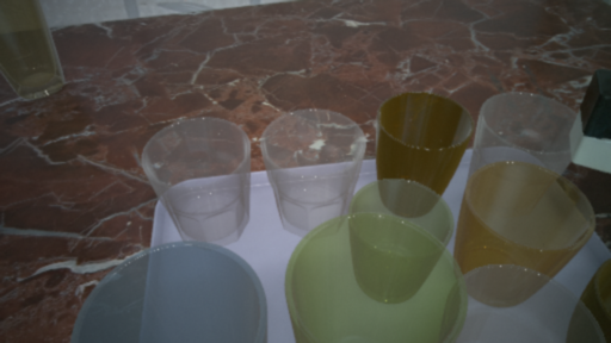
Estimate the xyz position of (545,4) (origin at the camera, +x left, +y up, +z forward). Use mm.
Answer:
(-400, 279, 746)

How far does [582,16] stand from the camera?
715 mm

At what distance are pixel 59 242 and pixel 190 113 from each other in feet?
0.679

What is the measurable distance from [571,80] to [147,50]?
0.579 meters

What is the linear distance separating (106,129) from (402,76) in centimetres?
37.3

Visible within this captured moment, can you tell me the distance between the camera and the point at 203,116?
0.535 meters

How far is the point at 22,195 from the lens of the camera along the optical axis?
445 millimetres

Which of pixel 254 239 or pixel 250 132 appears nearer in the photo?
pixel 254 239

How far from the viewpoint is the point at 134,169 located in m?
0.470

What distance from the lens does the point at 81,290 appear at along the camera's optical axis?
1.211 ft

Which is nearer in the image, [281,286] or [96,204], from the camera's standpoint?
[281,286]

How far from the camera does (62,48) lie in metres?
0.652

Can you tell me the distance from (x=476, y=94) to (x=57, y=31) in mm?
619

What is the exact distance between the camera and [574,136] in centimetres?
25.4

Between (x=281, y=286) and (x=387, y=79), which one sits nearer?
(x=281, y=286)

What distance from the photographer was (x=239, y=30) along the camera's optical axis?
68.7 cm

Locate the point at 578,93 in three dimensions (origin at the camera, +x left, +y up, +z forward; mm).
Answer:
(-342, 98, 563)

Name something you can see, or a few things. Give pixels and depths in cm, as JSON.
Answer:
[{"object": "clear glass", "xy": [300, 142], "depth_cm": 40.3}, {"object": "dark amber glass", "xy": [418, 138], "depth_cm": 42.0}]
